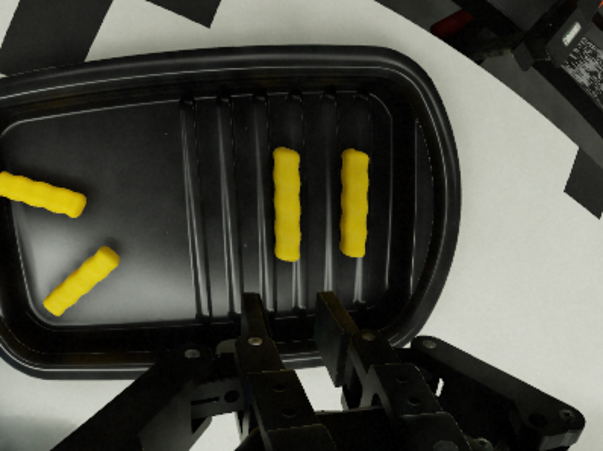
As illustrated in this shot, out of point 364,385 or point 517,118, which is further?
point 517,118

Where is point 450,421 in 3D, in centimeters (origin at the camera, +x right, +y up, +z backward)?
(3.3, -4.0, -8.0)

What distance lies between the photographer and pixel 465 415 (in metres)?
0.109

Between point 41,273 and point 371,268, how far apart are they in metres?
0.179

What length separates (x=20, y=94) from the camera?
0.148 meters

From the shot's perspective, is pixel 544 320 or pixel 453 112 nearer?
pixel 453 112

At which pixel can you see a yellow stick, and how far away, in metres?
(37,191), 0.172 metres

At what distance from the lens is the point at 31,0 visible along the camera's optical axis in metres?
0.162

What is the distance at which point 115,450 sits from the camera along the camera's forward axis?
0.233ft

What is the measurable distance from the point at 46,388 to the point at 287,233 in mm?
173

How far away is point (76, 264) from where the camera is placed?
19.6cm

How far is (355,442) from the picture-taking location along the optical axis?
0.084 metres

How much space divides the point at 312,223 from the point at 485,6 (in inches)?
6.26

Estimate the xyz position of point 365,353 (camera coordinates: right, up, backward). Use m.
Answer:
(0.020, -0.036, -0.119)

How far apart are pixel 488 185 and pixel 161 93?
0.617 feet

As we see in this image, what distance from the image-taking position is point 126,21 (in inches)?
6.98

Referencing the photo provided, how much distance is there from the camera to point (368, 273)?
231 mm
